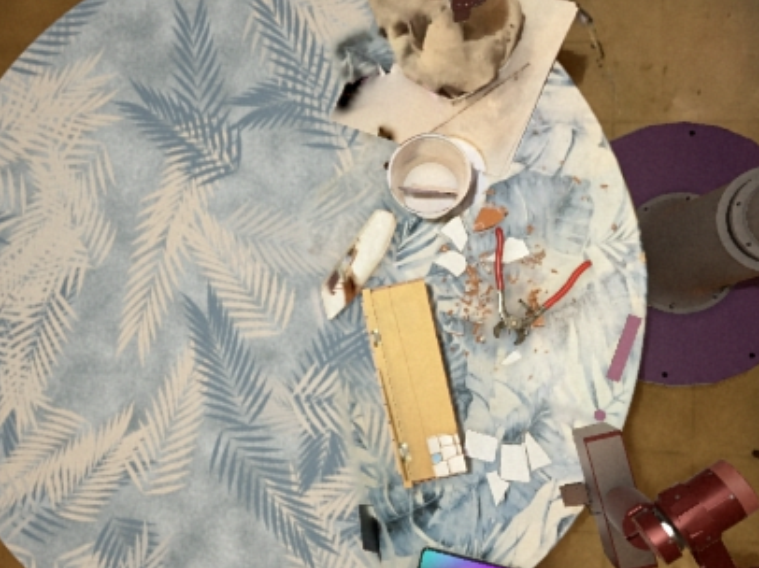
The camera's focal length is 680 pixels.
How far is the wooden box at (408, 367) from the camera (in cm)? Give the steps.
Physical size ~ 27.8 cm
Edge pixels: (390, 284), (434, 479)
Apparent size = sqrt((434 - 390)**2 + (479 - 284)**2) = 200 px
Distance = focal length * physical size / apparent size = 680 * 27.8 / 200 = 94.5 cm
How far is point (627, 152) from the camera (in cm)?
143.7
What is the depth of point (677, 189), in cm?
142.3
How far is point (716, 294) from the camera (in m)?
1.397
